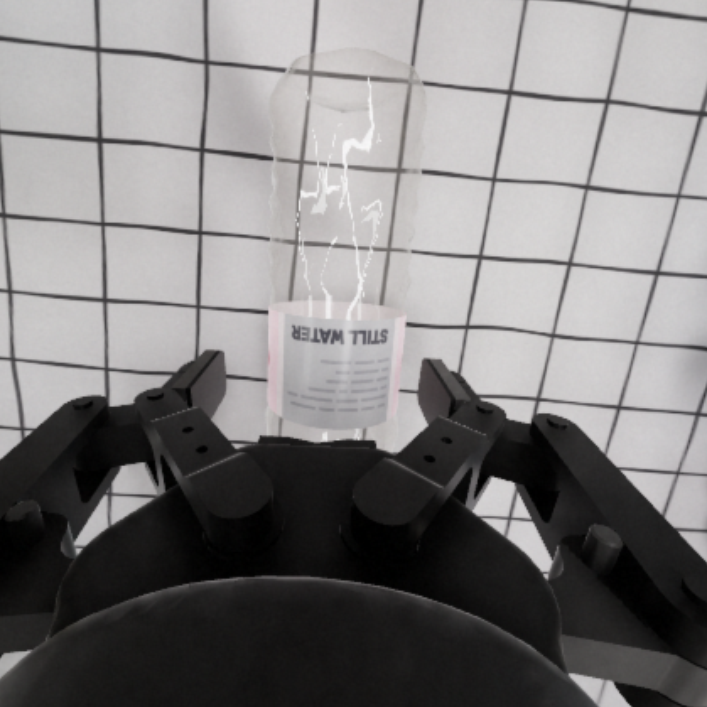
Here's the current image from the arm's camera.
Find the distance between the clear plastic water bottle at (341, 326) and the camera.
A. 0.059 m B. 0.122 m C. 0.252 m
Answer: B. 0.122 m
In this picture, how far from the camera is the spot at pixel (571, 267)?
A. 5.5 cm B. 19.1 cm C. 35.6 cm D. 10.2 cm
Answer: B. 19.1 cm
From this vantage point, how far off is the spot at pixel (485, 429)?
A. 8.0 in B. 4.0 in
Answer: B. 4.0 in
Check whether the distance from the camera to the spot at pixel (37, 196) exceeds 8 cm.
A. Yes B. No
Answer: A. Yes
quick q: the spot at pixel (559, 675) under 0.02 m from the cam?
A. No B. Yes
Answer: A. No
